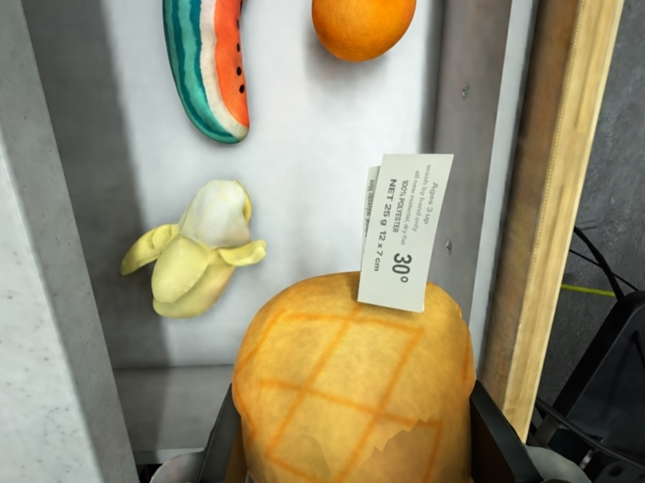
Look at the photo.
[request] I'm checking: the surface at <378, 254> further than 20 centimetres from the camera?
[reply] No
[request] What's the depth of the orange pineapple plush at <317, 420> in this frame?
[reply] Roughly 9.1 centimetres
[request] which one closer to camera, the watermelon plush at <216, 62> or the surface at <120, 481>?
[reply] The surface at <120, 481>
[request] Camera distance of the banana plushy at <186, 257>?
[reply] Roughly 23.9 centimetres
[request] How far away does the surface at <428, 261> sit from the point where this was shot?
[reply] Roughly 10.1 centimetres
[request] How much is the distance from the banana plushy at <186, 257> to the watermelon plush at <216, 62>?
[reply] Roughly 12.5 centimetres
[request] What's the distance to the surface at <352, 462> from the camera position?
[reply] Roughly 8.8 centimetres
